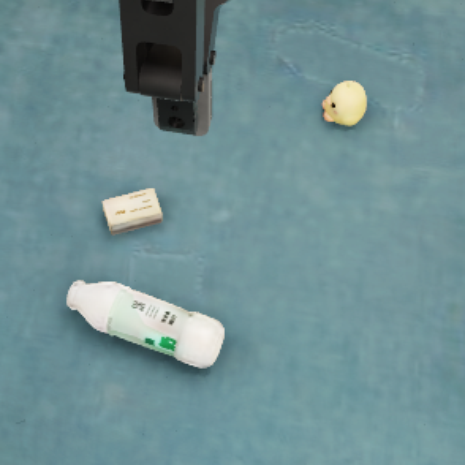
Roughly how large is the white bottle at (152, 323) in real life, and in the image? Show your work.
Physical size: about 11.9 cm
Edges: (69, 292), (219, 348)
Apparent size = sqrt((219 - 69)^2 + (348 - 292)^2) = 160 px
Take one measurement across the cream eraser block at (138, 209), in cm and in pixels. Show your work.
Physical size: about 4.4 cm
Edges: (106, 218), (159, 204)
Apparent size = sqrt((159 - 106)^2 + (218 - 204)^2) = 55 px
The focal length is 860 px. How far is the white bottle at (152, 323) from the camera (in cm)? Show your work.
Distance = focal length * physical size / apparent size = 860 * 11.9 / 160 = 64.0 cm
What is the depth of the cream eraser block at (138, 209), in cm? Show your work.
Distance = focal length * physical size / apparent size = 860 * 4.4 / 55 = 68.8 cm
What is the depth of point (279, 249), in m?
0.683
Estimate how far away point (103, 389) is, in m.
0.638
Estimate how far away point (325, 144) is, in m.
0.727
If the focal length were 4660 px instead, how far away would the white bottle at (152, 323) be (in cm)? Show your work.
Distance = focal length * physical size / apparent size = 4660 * 11.9 / 160 = 346.6 cm
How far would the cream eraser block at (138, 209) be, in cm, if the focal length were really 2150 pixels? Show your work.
Distance = focal length * physical size / apparent size = 2150 * 4.4 / 55 = 172.0 cm
